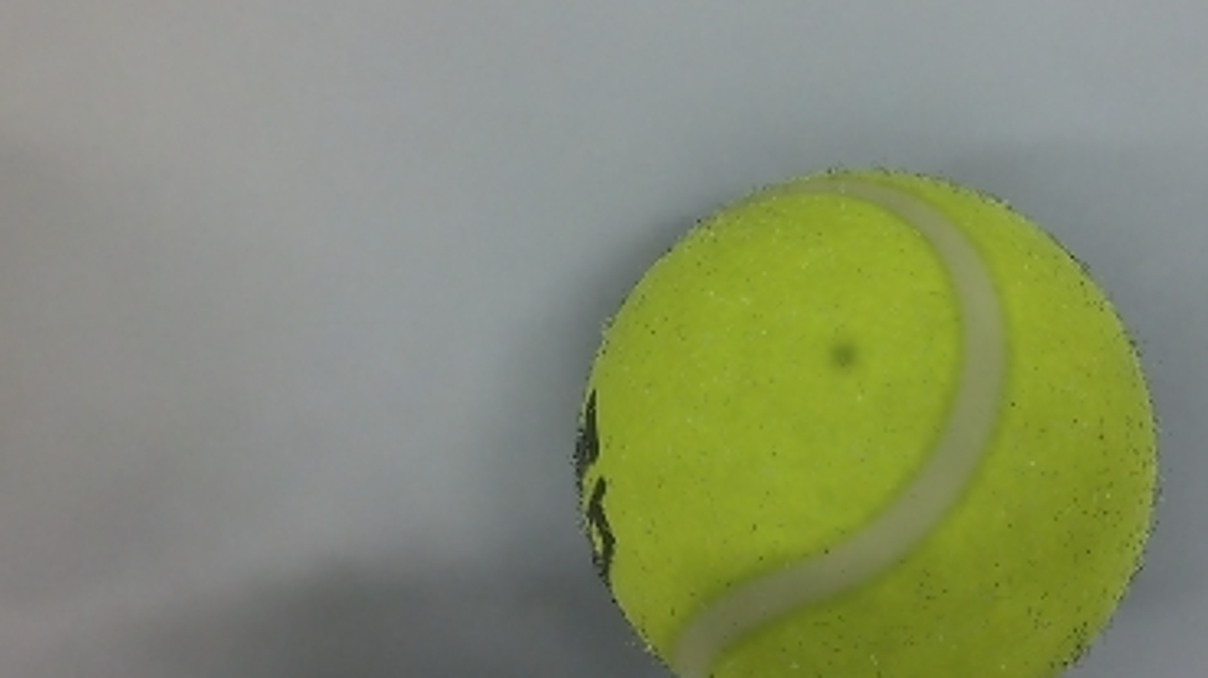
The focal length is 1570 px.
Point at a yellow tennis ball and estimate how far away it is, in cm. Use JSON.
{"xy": [888, 499], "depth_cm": 15.2}
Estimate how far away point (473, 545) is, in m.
0.22
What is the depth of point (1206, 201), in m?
0.21
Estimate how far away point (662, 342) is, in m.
0.16
